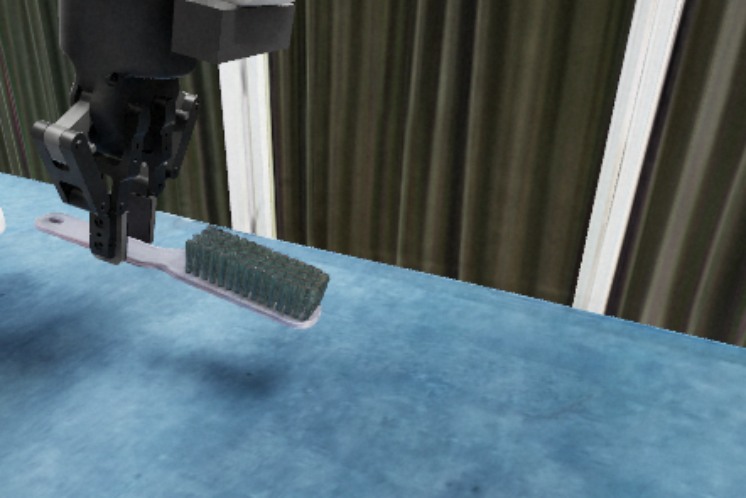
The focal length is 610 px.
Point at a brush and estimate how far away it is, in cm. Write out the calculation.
Location: (233, 281)
Opposite edges: (216, 296), (239, 238)
Size in pixels = √((239 - 216)² + (296 - 238)²) = 62 px
Real size ≈ 4.2 cm
Depth = focal length × real size / size in pixels = 610 × 4.2 / 62 = 41.3 cm
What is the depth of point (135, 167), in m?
0.366
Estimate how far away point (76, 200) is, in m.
0.353
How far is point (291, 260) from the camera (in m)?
0.391
